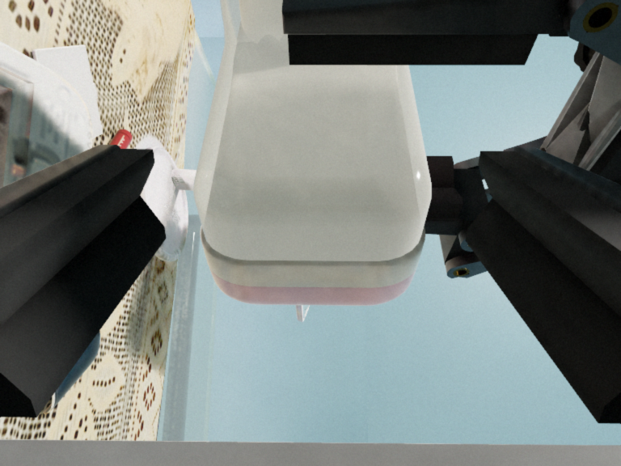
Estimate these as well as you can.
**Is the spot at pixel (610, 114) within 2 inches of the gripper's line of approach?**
no

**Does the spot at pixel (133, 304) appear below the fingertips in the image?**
yes

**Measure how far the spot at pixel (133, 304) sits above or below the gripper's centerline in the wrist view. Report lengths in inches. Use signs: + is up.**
-8.6

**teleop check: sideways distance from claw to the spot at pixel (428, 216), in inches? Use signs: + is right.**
+1.5

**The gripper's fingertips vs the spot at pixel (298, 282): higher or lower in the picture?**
higher

